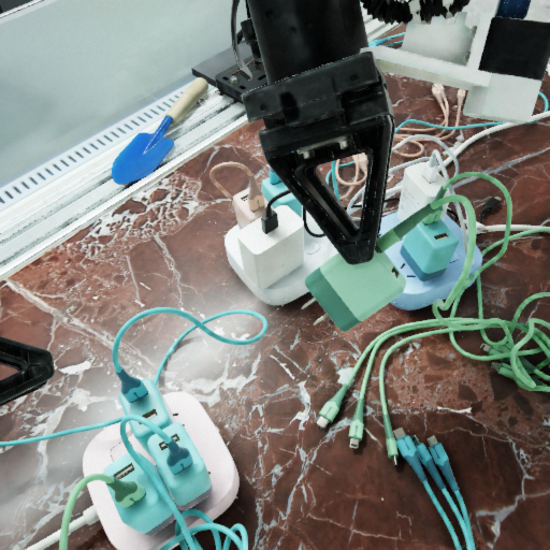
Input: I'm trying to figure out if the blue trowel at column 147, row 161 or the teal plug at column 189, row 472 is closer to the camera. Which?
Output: the teal plug
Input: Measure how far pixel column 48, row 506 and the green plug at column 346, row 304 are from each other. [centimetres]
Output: about 28.0 cm
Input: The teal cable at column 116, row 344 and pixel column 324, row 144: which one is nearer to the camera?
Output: pixel column 324, row 144
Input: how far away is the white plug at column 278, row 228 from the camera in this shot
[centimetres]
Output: about 41.7 cm
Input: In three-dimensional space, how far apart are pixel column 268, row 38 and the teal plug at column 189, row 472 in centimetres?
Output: about 25.6 cm
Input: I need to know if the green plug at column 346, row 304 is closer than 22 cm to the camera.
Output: no
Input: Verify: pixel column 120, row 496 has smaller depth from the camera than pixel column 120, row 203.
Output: yes
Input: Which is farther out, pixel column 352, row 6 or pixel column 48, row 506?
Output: pixel column 48, row 506
